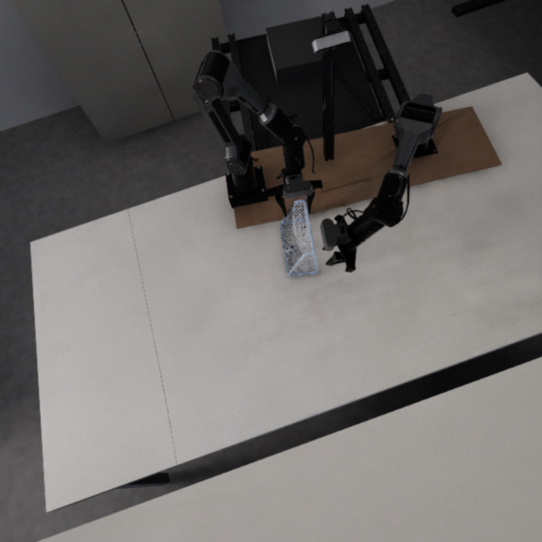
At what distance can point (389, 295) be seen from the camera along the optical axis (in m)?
1.186

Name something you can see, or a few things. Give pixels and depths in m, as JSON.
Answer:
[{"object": "goal", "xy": [283, 241], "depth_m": 1.297}]

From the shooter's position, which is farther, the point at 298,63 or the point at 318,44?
the point at 298,63

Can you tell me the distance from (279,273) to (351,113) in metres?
0.702

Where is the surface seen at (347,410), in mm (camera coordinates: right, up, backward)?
(327, -594, -1773)

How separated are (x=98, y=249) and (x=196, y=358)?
52.3 cm

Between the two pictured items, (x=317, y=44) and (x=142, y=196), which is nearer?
(x=317, y=44)

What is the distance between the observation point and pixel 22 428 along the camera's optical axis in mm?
1910

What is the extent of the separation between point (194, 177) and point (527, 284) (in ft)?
5.994

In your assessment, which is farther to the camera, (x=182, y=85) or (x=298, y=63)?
(x=182, y=85)

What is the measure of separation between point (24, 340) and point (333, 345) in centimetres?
171.9

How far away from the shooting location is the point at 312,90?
1.610 meters

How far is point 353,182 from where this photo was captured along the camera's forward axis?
1.361 meters

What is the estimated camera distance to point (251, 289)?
1249 mm

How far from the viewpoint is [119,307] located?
4.185ft

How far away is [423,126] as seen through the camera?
3.252 ft

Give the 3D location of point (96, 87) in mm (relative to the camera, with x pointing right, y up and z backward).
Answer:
(-944, 995, -2259)

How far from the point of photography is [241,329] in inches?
47.09
